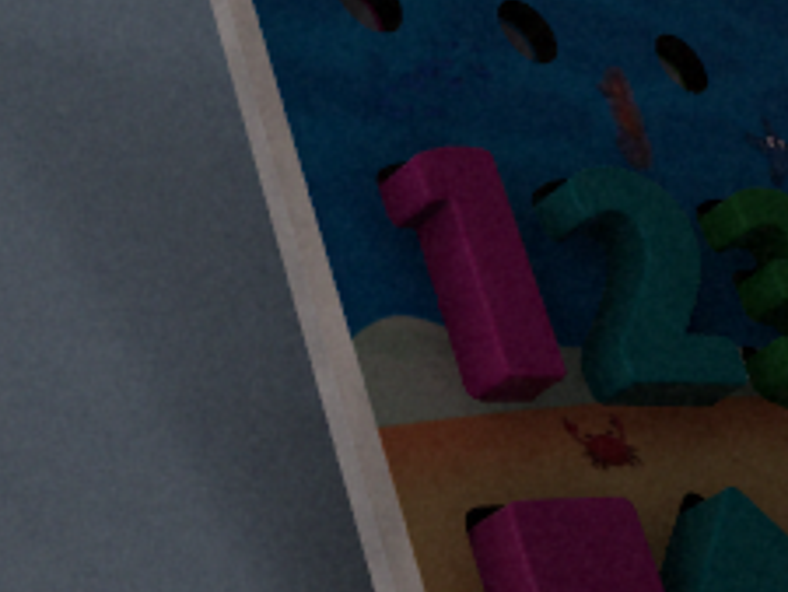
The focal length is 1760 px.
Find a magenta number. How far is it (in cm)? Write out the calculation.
Pixel: (499, 331)
Edge pixels: (427, 151), (521, 402)
Apparent size = √((521 - 427)² + (402 - 151)²) = 268 px
True size ≈ 3.6 cm
Distance = focal length × true size / apparent size = 1760 × 3.6 / 268 = 23.6 cm
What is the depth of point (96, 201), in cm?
28.7
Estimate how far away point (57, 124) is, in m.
0.302
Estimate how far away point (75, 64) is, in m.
0.323
